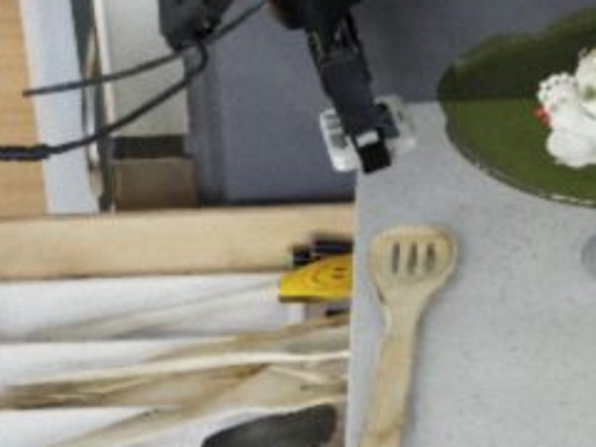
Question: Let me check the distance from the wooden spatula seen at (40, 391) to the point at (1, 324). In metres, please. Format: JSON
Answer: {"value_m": 0.14}

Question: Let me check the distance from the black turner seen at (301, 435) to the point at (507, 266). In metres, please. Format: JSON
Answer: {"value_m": 0.18}

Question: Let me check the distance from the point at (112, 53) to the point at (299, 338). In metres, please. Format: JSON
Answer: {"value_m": 0.31}

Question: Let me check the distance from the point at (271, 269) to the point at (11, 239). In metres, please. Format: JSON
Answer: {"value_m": 0.21}

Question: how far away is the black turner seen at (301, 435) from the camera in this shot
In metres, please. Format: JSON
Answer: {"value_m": 1.37}

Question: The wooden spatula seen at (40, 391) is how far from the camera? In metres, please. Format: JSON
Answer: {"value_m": 1.49}

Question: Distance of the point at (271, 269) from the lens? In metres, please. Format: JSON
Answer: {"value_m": 1.61}

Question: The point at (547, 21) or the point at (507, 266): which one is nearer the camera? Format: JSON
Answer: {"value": "point at (507, 266)"}

